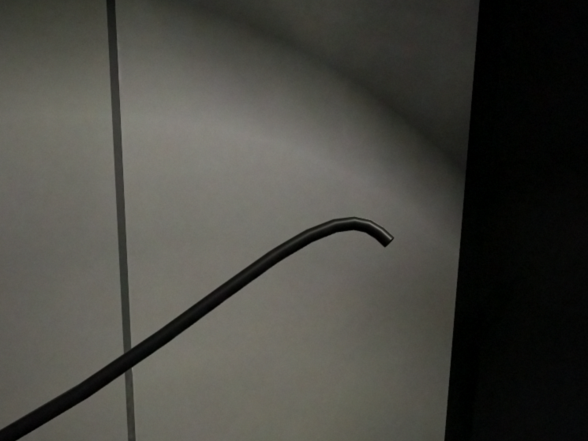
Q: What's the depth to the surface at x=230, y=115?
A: 782 millimetres
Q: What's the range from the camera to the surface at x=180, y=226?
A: 750 millimetres
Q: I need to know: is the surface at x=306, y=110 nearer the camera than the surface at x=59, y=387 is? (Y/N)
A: N
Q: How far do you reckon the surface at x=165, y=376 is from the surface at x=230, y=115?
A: 450 millimetres
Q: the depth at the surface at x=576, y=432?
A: 1302 millimetres
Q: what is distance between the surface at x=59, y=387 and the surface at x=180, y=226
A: 289 millimetres
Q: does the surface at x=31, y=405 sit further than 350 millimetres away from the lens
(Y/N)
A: Y
